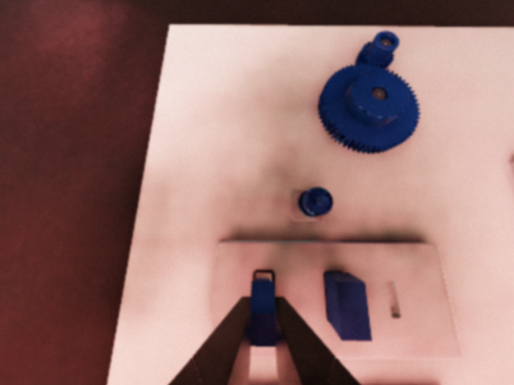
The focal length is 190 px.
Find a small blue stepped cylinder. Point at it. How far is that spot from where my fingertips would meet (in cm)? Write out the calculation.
Where the fingertips would meet: pixel (260, 309), depth ~ 8.0 cm
Small blue stepped cylinder: pixel (321, 198), depth ~ 8.4 cm
Ahead = object depth - fingertip depth = 8.4 - 8.0 = 0.4 cm
Right of the fingertips ~ 2.6 cm
Down from the fingertips ~ -4.5 cm
Distance = sqrt(ahead**2 + right**2 + down**2) = sqrt(0.4**2 + 2.6**2 + (-4.5)**2) = 5.2 cm
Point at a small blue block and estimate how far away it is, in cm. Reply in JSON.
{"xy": [261, 338], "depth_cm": 6.6}
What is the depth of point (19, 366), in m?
0.100
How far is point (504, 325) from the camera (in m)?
0.100
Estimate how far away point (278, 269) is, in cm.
9.9
